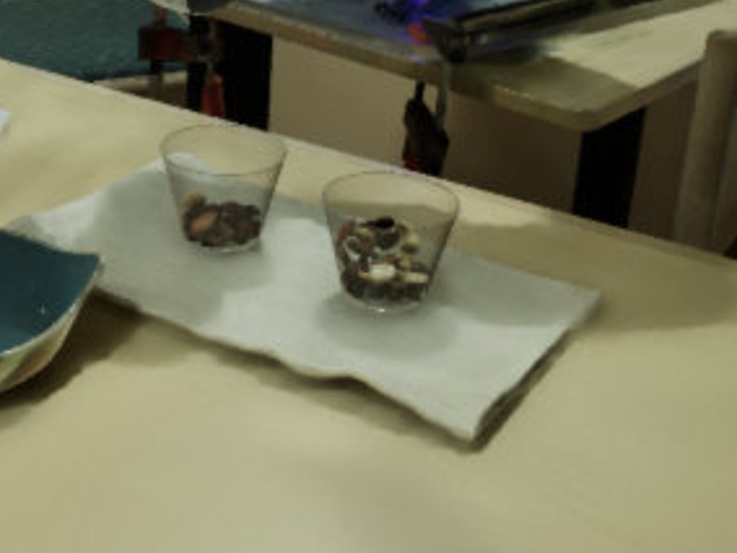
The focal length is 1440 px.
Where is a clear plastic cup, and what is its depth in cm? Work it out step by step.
Location: (393, 273)
Edges: (332, 242), (445, 242)
Apparent size = 445 - 332 = 113 px
True size ~ 7.1 cm
Depth = focal length * true size / apparent size = 1440 * 7.1 / 113 = 90.5 cm
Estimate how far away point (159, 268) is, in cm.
97.5
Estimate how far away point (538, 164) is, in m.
2.619
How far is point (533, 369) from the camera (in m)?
0.871
